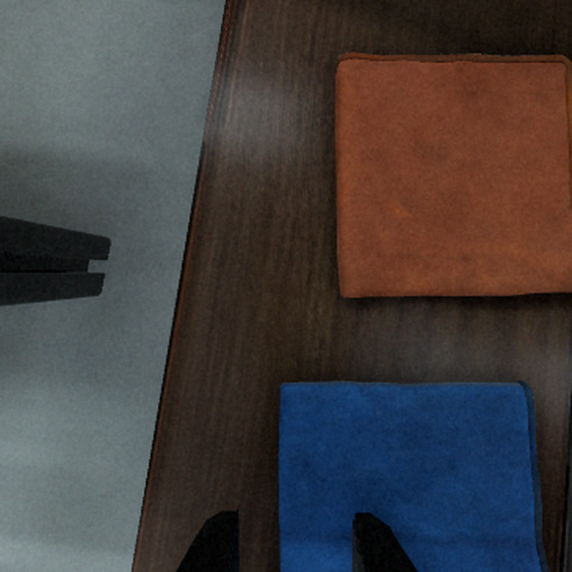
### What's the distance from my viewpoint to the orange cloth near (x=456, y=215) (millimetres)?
I'd say 149 mm.

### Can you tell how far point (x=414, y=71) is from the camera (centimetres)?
Around 14.3 cm.

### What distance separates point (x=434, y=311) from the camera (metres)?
The depth is 0.157 m.

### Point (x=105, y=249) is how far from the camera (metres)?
The camera is 0.242 m from point (x=105, y=249).

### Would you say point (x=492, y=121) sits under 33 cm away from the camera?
yes

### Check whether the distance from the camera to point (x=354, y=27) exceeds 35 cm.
no

